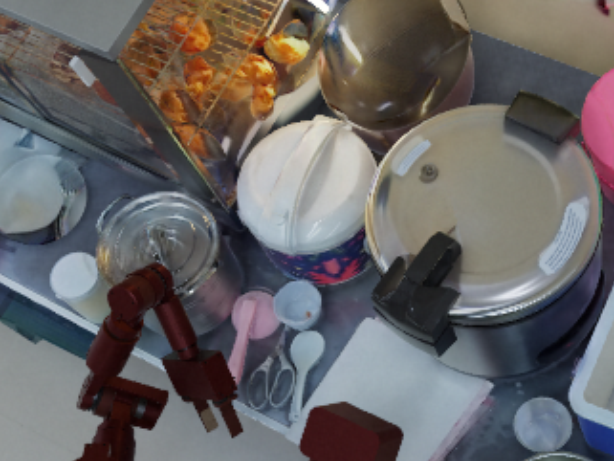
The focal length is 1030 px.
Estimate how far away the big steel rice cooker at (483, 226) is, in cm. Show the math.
Real size ≈ 47.2 cm
Opposite edges: (478, 105), (491, 378)
Apparent size = √((491 - 478)² + (378 - 105)²) = 273 px
Distance = focal length · real size / apparent size = 1030 · 47.2 / 273 = 178.1 cm
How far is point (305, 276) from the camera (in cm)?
195.5
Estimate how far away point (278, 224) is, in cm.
180.3
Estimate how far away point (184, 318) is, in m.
1.730
